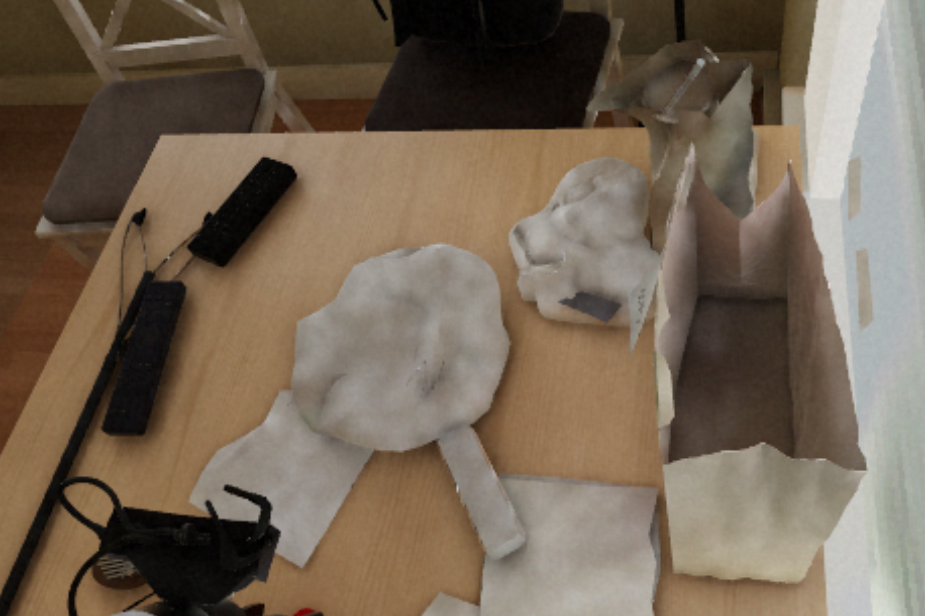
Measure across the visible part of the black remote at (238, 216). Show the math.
Actual span ≈ 16.5 cm
Edges: (202, 260), (284, 163)
Apparent span = √((284 - 202)² + (260 - 163)²) = 127 px
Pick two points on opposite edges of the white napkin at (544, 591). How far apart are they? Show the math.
Actual span ≈ 15.5 cm
Edges: (483, 582), (652, 608)
Apparent span = √((652 - 483)² + (608 - 582)²) = 171 px
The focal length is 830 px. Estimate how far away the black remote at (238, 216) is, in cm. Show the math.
Depth = focal length × actual span / apparent span = 830 × 16.5 / 127 = 107.8 cm
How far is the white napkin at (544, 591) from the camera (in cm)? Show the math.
Depth = focal length × actual span / apparent span = 830 × 15.5 / 171 = 75.2 cm
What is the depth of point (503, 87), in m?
1.52
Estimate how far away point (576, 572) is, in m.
0.74
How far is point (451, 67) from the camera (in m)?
1.58
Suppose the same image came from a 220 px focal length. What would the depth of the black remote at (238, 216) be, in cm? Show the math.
Depth = focal length × actual span / apparent span = 220 × 16.5 / 127 = 28.6 cm
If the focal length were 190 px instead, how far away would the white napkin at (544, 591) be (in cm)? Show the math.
Depth = focal length × actual span / apparent span = 190 × 15.5 / 171 = 17.2 cm
